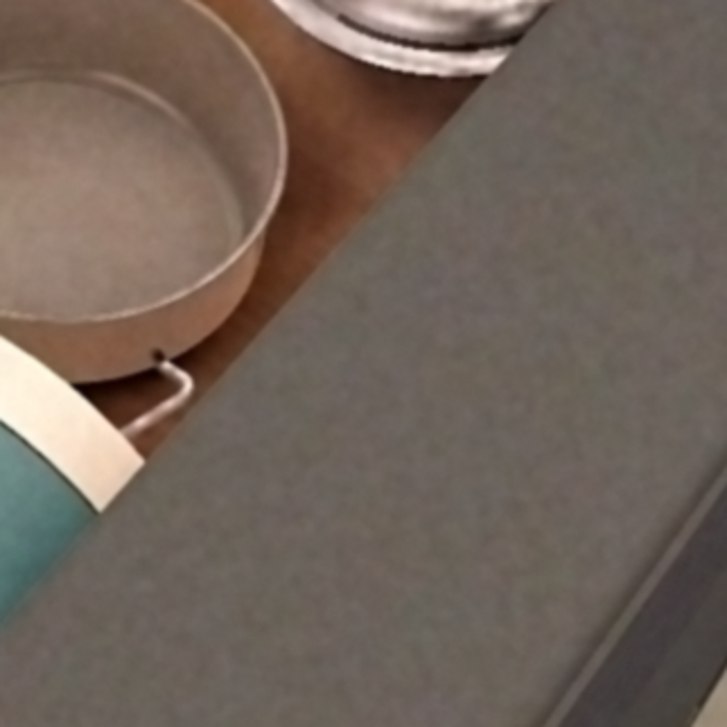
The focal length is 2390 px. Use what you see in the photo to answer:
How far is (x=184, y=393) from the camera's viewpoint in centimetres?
44.1

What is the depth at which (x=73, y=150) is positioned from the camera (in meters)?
0.50

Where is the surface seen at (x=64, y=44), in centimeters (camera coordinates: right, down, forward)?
(-6.4, -6.8, 51.1)

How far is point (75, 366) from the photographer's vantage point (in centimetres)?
46.4

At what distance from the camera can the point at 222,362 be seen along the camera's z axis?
48.2 centimetres

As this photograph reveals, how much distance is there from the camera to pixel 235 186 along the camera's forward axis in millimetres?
503

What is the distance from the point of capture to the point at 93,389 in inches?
18.68

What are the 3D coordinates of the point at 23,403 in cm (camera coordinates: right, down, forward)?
(-4.2, 0.5, 29.6)

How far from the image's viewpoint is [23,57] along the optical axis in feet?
1.68

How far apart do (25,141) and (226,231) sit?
0.05m

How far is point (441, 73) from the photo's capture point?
476 mm

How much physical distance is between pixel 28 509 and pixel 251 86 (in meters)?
0.21
